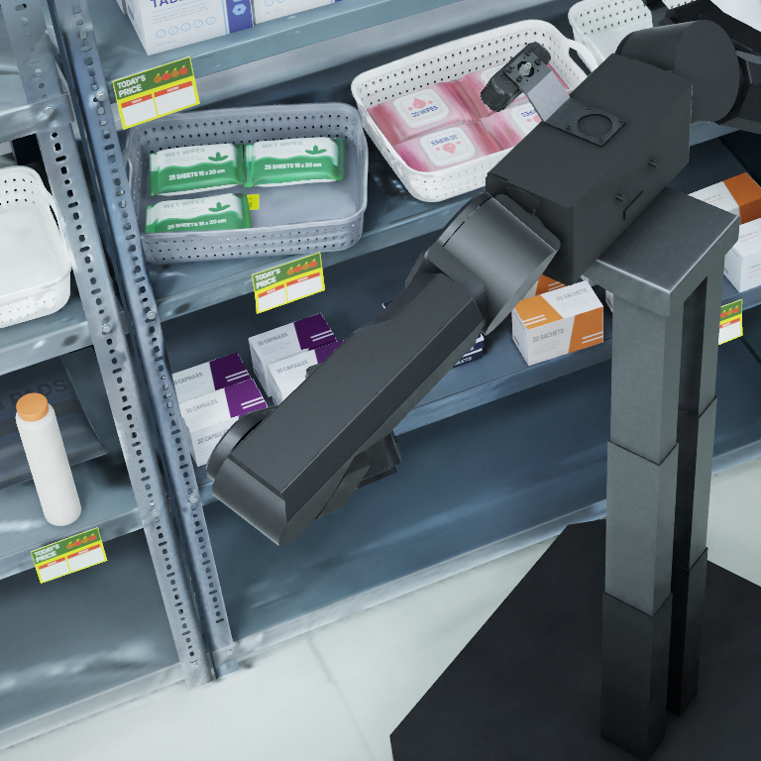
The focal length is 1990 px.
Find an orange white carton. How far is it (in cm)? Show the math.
Position in the image: (578, 316)
Edge pixels: (512, 337), (603, 308)
Size in the image = sqrt((603 - 512)^2 + (337 - 308)^2) = 96 px
Physical size ≈ 15.7 cm
Depth = focal length * physical size / size in the image = 1990 * 15.7 / 96 = 325.4 cm
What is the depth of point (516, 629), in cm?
307.3
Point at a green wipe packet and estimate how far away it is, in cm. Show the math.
Position in the image: (226, 170)
Edge pixels: (149, 174), (243, 164)
Size in the image = sqrt((243 - 149)^2 + (174 - 164)^2) = 95 px
Physical size ≈ 13.5 cm
Depth = focal length * physical size / size in the image = 1990 * 13.5 / 95 = 282.8 cm
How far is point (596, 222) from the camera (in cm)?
219.9
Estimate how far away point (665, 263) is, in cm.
223.5
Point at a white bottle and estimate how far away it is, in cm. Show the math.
Position in the image: (44, 468)
Edge pixels: (29, 464), (66, 454)
Size in the image = sqrt((66 - 29)^2 + (464 - 454)^2) = 38 px
Physical size ≈ 5.4 cm
Depth = focal length * physical size / size in the image = 1990 * 5.4 / 38 = 282.8 cm
